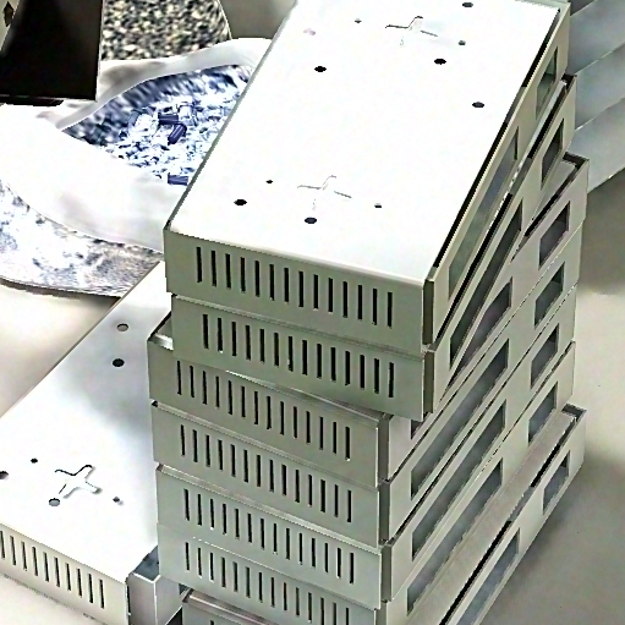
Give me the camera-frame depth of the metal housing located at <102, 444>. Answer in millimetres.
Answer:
1216 mm
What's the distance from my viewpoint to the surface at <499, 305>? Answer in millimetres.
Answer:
1140 mm
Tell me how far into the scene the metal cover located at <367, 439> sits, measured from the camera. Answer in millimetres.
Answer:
1069 mm
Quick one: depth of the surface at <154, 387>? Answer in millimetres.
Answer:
1105 mm
